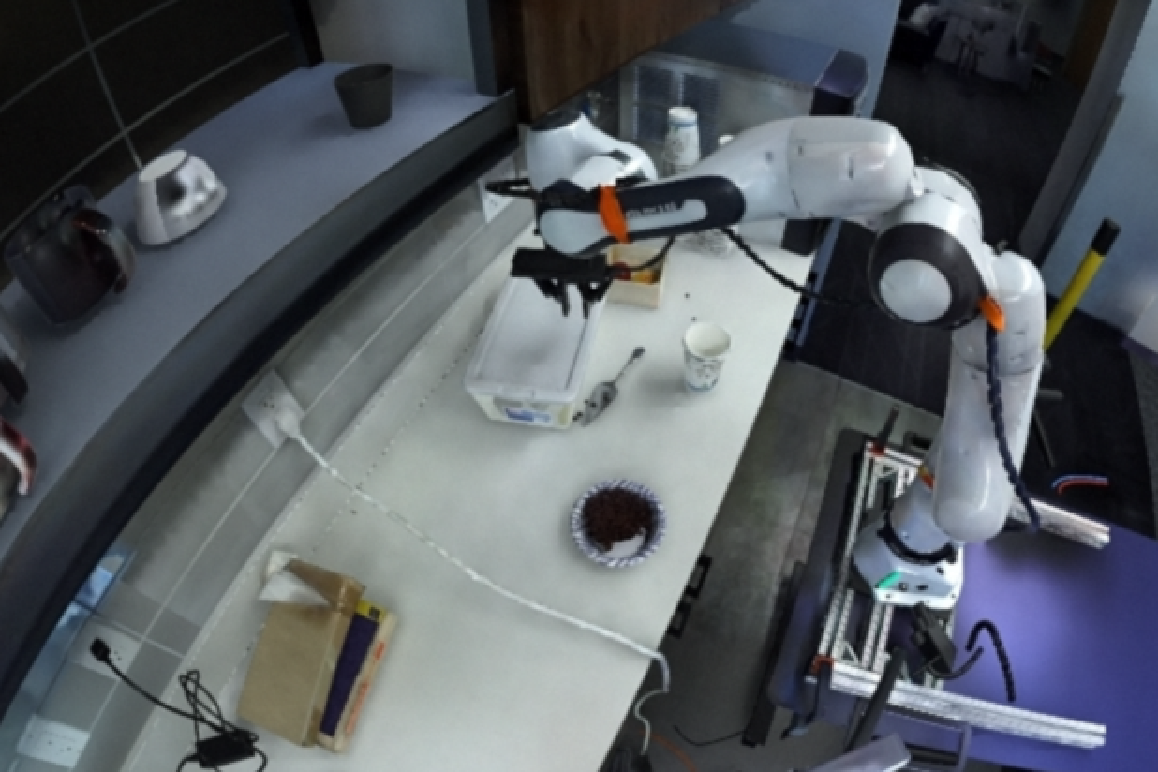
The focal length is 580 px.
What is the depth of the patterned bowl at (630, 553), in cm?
90.9
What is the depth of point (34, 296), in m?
0.24
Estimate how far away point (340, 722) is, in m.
0.67
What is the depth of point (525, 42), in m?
0.45
